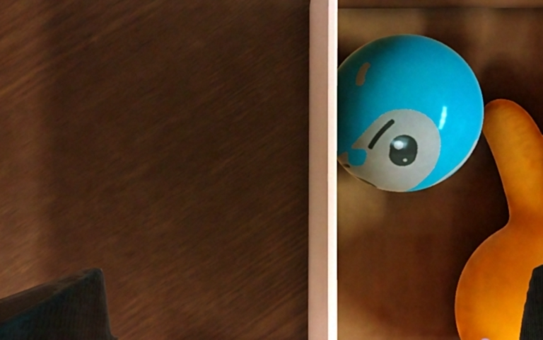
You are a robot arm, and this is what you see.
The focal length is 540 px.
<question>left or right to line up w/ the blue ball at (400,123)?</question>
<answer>right</answer>
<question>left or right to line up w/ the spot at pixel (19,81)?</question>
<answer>left</answer>
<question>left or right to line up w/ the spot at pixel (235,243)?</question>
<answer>left</answer>
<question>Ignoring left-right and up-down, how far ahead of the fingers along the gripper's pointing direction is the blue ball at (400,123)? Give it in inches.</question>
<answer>4</answer>
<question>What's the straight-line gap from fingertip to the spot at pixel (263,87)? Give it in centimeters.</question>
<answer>16</answer>
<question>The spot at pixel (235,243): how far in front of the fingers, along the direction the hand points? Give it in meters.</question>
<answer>0.14</answer>
